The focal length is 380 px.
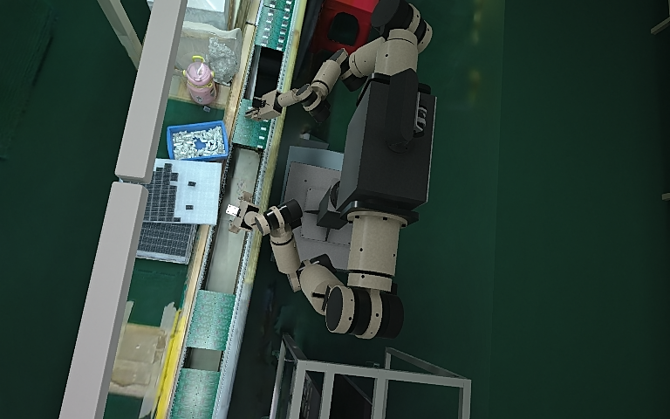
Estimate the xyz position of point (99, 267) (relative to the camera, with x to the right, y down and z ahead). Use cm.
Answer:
(-36.4, 9.0, 58.1)

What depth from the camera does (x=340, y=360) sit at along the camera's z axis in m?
2.028

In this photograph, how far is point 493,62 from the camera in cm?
263.2

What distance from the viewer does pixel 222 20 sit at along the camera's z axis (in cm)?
136.8

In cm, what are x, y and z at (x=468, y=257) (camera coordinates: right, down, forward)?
(81.8, 29.1, 229.3)

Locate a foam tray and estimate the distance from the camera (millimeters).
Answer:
(164, 238), 1221 millimeters

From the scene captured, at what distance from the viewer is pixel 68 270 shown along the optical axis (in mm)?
1871

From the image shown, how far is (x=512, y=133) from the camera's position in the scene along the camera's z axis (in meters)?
2.540

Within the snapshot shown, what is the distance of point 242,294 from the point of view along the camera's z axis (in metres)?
1.292

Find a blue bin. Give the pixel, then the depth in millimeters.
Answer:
[170, 131], 1319 millimeters

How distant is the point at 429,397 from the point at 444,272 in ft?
2.280

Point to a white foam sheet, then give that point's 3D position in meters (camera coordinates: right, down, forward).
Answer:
[198,170], at (-0.464, -0.132, 1.276)

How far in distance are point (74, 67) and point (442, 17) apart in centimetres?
233.3

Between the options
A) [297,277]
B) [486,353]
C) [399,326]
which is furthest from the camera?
[486,353]

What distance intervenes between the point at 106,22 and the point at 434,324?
8.448 feet

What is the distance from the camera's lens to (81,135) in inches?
79.29

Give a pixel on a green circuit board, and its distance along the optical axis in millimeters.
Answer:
(202, 324), 1258 millimeters

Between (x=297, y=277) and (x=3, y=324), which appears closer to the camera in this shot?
(x=297, y=277)

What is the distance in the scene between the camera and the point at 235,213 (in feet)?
3.809

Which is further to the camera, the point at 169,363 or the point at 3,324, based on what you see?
the point at 3,324

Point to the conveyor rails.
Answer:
[173, 363]

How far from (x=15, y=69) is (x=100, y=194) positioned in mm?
834
